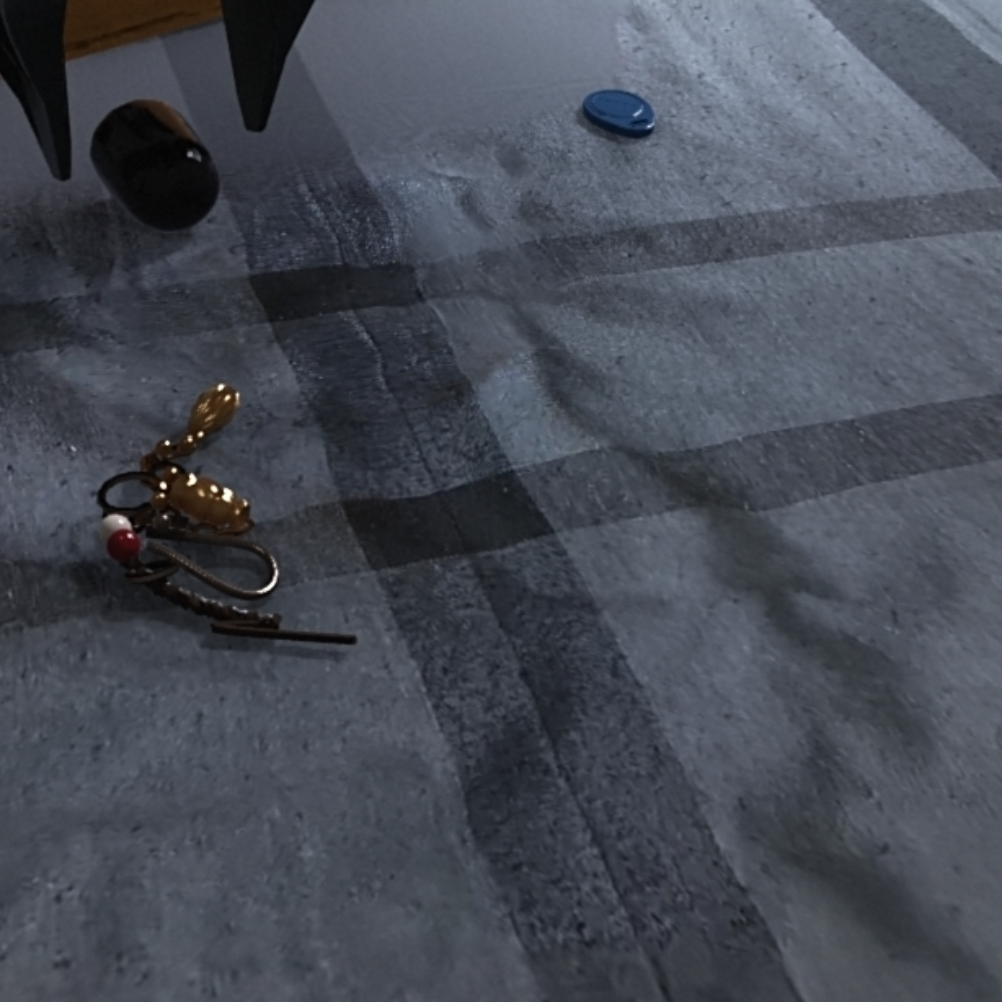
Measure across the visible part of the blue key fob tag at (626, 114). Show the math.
Actual size ~ 3.2 cm
Endpoints: (584, 100), (655, 124)
Size in the image = sqrt((655 - 584)**2 + (124 - 100)**2) = 75 px
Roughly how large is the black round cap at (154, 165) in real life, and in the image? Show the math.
Actual size ~ 5.0 cm
Endpoints: (113, 109), (198, 223)
Size in the image = sqrt((198 - 113)**2 + (223 - 109)**2) = 142 px
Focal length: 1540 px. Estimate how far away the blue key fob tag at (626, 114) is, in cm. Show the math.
Depth = focal length * actual size / size in the image = 1540 * 3.2 / 75 = 65.7 cm
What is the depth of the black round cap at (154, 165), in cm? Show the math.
Depth = focal length * actual size / size in the image = 1540 * 5.0 / 142 = 54.2 cm
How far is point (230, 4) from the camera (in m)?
0.541
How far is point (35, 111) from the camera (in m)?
0.513
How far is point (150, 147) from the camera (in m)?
0.523
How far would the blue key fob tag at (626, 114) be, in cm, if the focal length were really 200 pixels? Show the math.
Depth = focal length * actual size / size in the image = 200 * 3.2 / 75 = 8.5 cm
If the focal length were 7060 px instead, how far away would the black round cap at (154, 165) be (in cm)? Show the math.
Depth = focal length * actual size / size in the image = 7060 * 5.0 / 142 = 248.6 cm
